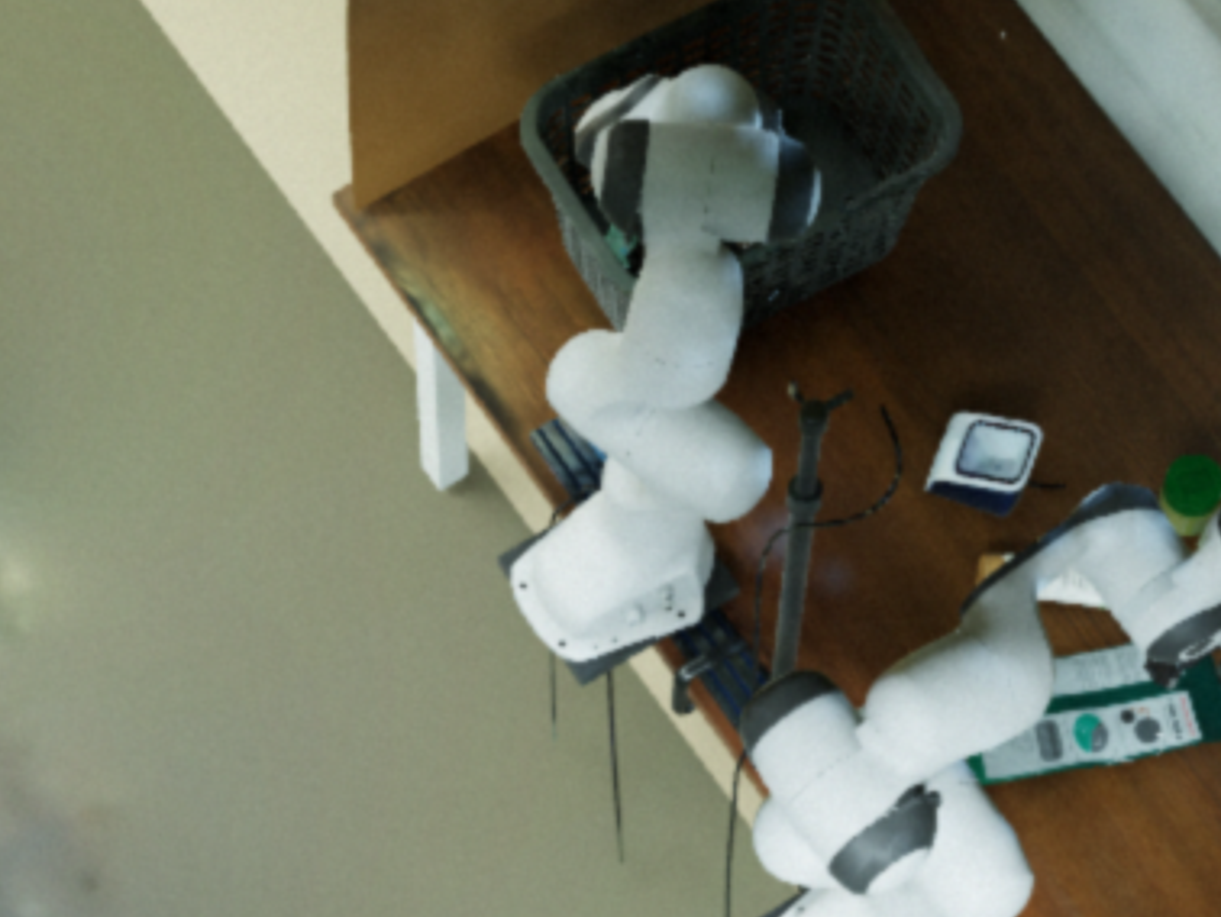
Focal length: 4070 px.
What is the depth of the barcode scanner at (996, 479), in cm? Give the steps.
Real span ~ 11.1 cm
Opposite edges: (986, 513), (1017, 419)
Apparent span = sqrt((1017 - 986)**2 + (513 - 419)**2) = 99 px
Distance = focal length * real span / apparent span = 4070 * 11.1 / 99 = 456.3 cm
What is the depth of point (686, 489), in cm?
410.7
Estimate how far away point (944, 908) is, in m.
3.947
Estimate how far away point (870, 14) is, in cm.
451.8
